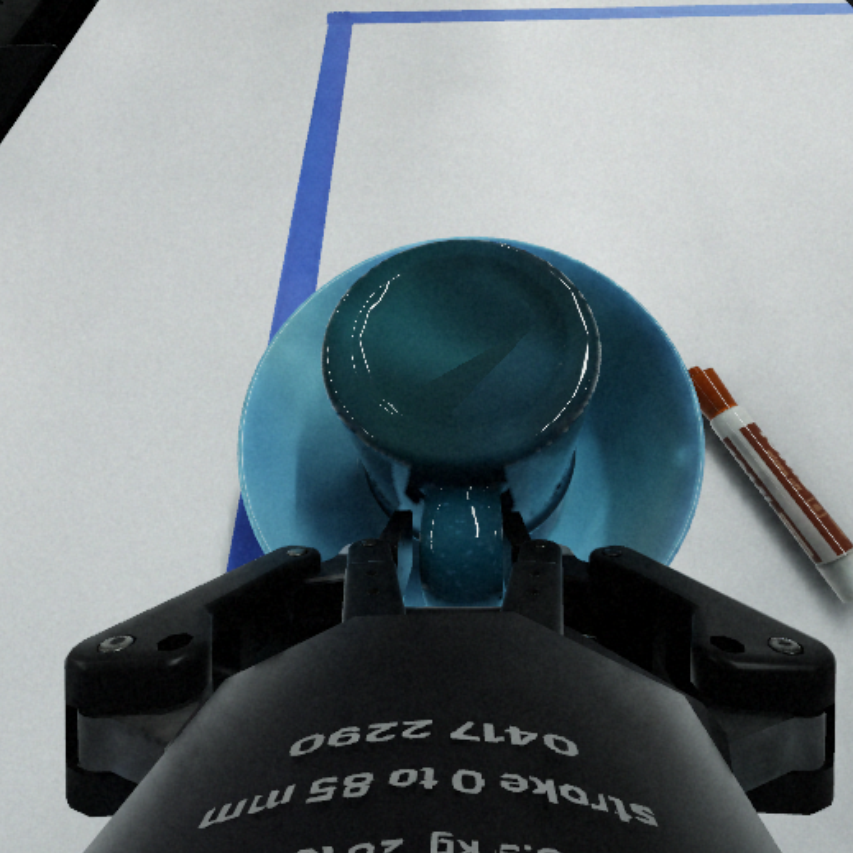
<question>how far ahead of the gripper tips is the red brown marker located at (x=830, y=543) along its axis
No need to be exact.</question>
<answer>1 inch</answer>
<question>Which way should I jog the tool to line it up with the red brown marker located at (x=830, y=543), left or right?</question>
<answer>Right</answer>
